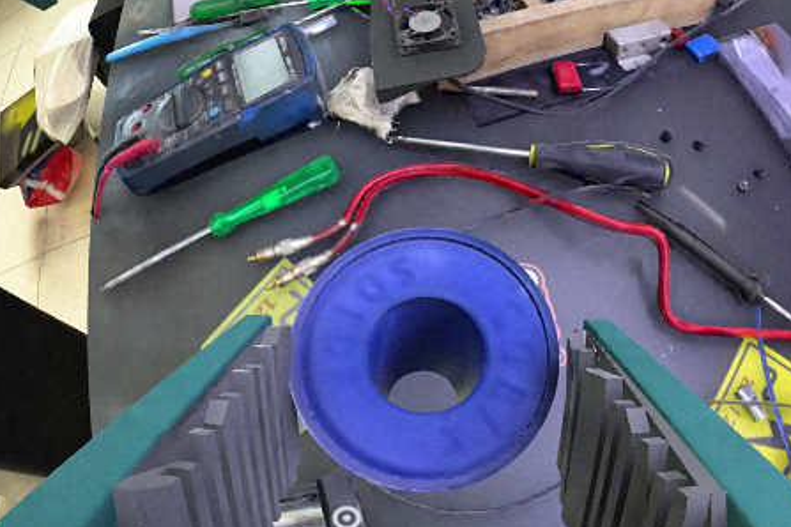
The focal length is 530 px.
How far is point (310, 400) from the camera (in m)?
0.07
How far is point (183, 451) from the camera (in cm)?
4.2
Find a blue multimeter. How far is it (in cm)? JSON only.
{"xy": [168, 128], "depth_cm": 34.6}
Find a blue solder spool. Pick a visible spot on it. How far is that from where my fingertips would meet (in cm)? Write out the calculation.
Where the fingertips would meet: at (426, 397), depth ≈ 7.8 cm
Blue solder spool: at (506, 326), depth ≈ 7.8 cm
Forward = object depth - fingertip depth = 7.8 - 7.8 = 0.0 cm
Right of the fingertips ≈ 1.2 cm
Down from the fingertips ≈ -1.1 cm
Straight-line distance = √(forward² + right² + down²) = √(0.0² + 1.2² + (-1.1)²) = 1.6 cm
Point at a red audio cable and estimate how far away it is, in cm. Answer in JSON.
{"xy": [662, 262], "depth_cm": 27.6}
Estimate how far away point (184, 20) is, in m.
0.45
